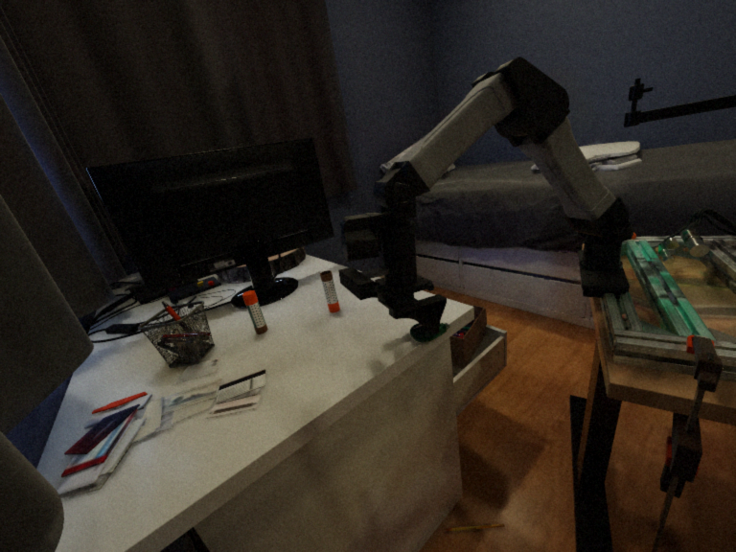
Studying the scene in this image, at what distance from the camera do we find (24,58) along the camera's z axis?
3.471ft

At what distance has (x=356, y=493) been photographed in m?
0.62

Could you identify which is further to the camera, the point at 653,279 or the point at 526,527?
the point at 526,527

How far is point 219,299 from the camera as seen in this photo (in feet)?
3.14

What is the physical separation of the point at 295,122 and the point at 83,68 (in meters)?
1.00

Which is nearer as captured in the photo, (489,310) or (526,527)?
(526,527)

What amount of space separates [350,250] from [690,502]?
4.113 feet

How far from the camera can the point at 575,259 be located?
1.55 metres

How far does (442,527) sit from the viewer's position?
89.3cm

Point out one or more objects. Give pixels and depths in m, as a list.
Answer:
- computer monitor (195, 227): 0.779 m
- mesh pen holder (199, 356): 0.621 m
- card (239, 383): 0.532 m
- paper voucher (199, 392): 0.529 m
- envelope (87, 476): 0.396 m

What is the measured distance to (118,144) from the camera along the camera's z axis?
133.2 centimetres

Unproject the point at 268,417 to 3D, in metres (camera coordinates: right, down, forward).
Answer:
(-0.153, 0.218, 0.449)

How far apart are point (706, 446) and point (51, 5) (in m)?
2.88

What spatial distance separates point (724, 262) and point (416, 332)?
2.061 ft

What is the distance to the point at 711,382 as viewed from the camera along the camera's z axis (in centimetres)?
31.4

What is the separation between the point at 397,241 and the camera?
1.521 ft

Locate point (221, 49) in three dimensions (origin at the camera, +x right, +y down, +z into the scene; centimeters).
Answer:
(-77.7, -120.5, 154.7)

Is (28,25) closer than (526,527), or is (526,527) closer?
(526,527)
